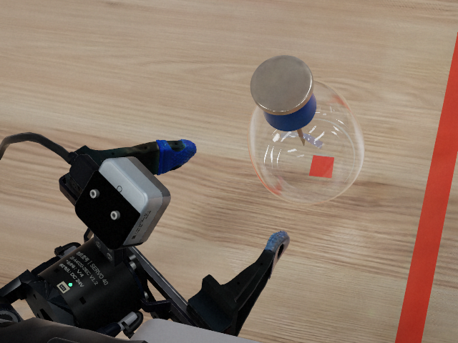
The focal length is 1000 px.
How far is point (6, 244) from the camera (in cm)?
91.6
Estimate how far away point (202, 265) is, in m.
0.865
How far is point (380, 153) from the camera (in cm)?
86.5
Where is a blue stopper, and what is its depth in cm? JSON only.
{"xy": [294, 83], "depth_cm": 73.2}
